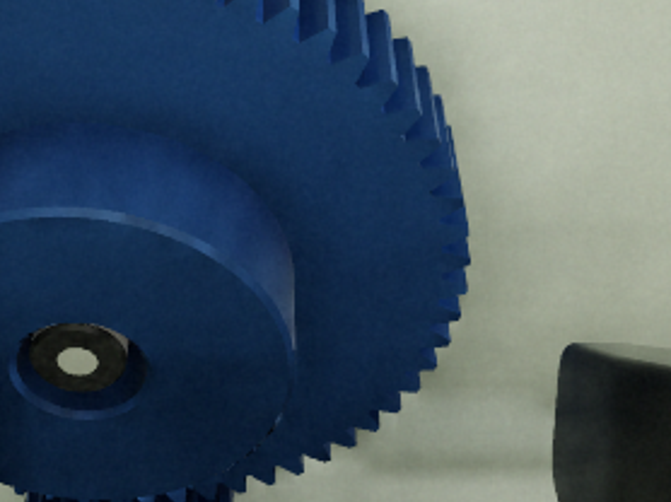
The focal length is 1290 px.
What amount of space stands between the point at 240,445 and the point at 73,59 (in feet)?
0.114

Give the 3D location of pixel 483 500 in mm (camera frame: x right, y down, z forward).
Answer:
(17, 28, 147)

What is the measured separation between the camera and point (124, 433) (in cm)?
10.6

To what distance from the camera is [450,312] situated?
112 millimetres

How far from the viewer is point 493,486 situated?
145 mm

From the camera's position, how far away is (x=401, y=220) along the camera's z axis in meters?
0.105

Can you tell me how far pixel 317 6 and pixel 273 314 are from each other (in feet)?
0.076

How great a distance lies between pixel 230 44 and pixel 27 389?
0.032m

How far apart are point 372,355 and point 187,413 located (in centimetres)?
1.9

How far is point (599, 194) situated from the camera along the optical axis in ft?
0.384

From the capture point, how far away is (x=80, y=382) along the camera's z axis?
103 millimetres

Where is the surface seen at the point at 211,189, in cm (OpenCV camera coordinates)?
(-0.9, -0.5, 9.7)

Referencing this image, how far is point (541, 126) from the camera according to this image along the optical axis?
11.2cm

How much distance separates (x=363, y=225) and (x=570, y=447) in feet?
0.090

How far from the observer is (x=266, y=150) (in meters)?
0.100

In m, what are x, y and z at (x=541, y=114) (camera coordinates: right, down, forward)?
(0.018, -0.012, 0.111)

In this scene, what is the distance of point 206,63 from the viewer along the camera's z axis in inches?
3.72
